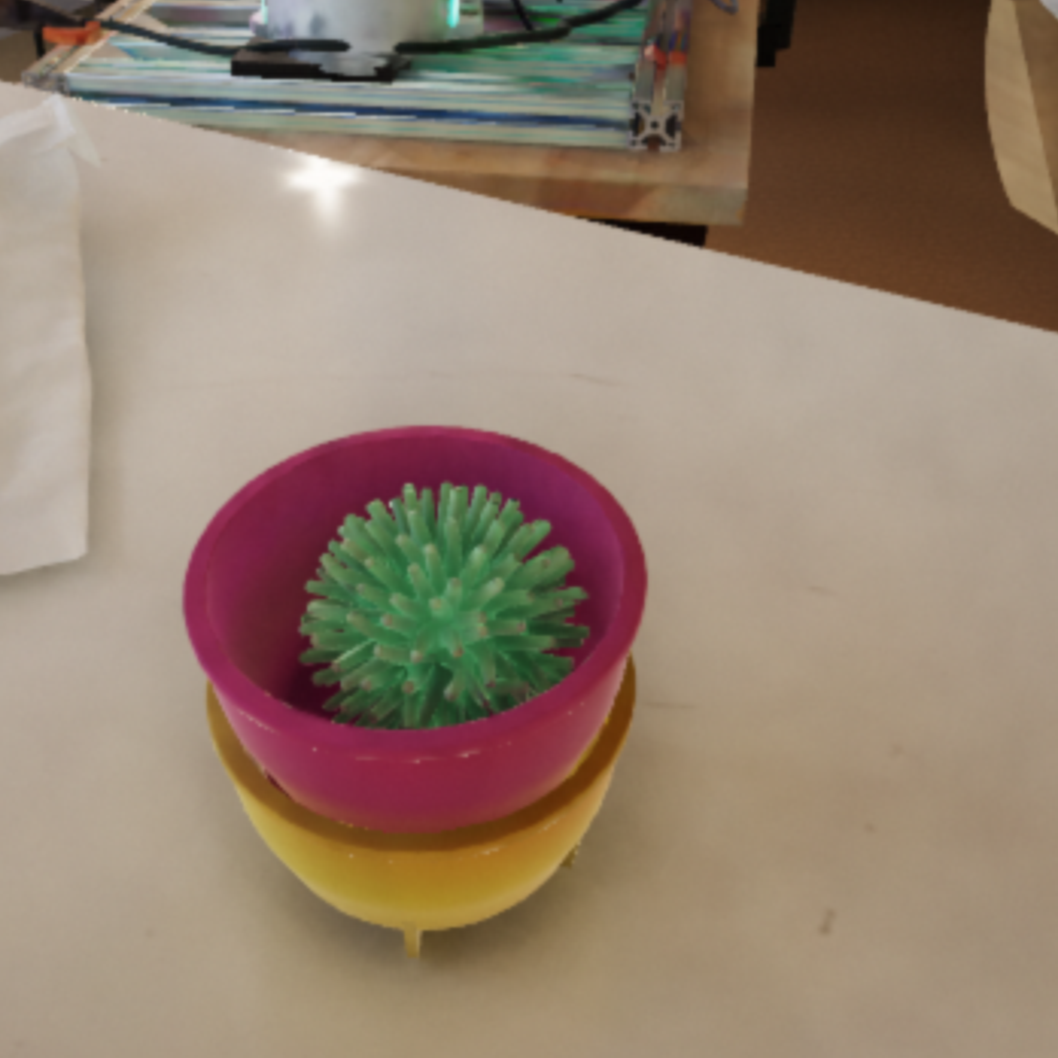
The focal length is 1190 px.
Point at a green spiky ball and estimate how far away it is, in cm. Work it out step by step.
Pixel: (411, 667)
Edge pixels: (307, 606), (573, 606)
Size in the image = 573 - 307 = 266 px
True size ~ 3.6 cm
Depth = focal length * true size / size in the image = 1190 * 3.6 / 266 = 16.1 cm
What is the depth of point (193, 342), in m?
0.301
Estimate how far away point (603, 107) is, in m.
0.850
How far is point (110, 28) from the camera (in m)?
0.987
